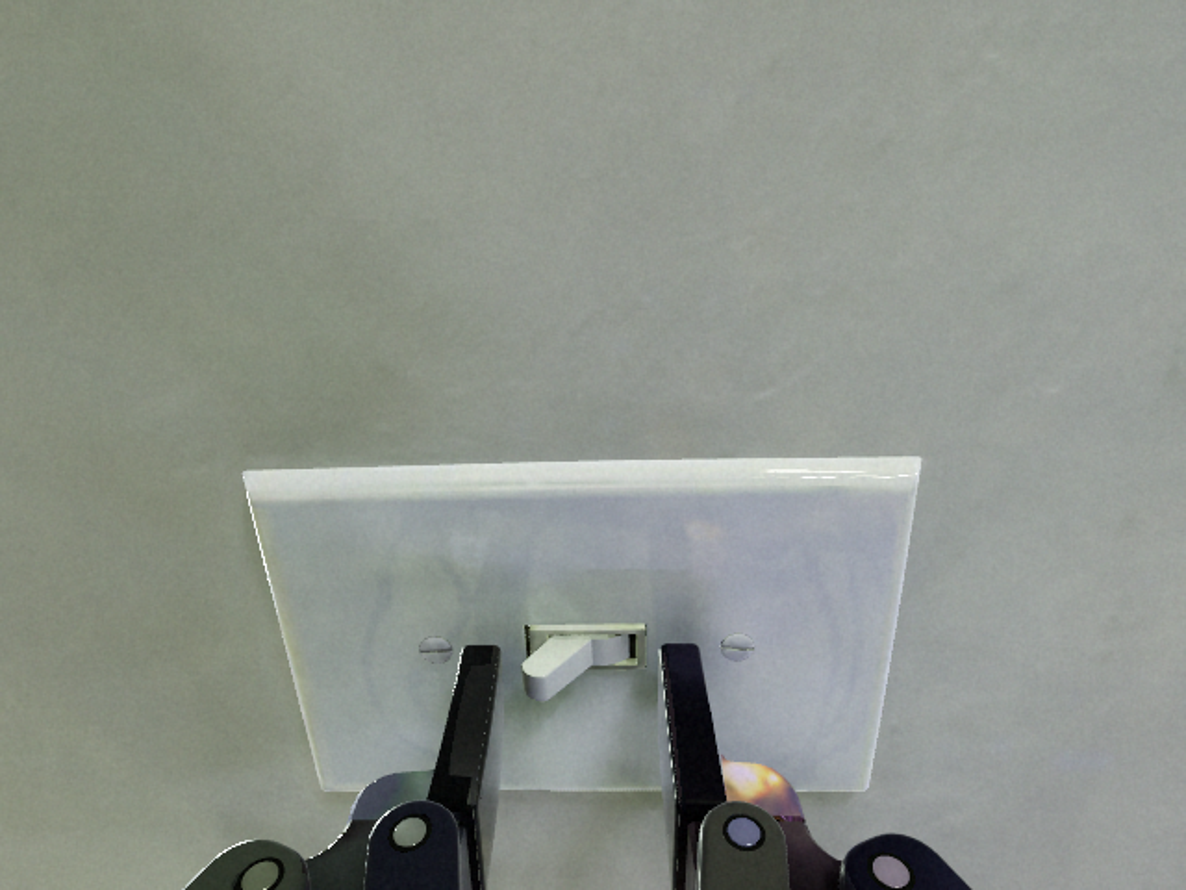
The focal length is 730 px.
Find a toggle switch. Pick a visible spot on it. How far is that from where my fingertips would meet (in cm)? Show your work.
Where the fingertips would meet: at (581, 684), depth: about 14.6 cm
Toggle switch: at (556, 657), depth: about 14.1 cm
Forward = object depth - fingertip depth = 14.1 - 14.6 = -0.5 cm
Right of the fingertips: about -0.5 cm
Down from the fingertips: about -0.7 cm
Distance = sqrt(forward^2 + right^2 + down^2) = sqrt((-0.5)^2 + (-0.5)^2 + (-0.7)^2) = 1.0 cm
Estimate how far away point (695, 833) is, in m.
0.106
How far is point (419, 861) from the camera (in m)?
0.095
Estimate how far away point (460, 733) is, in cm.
12.0
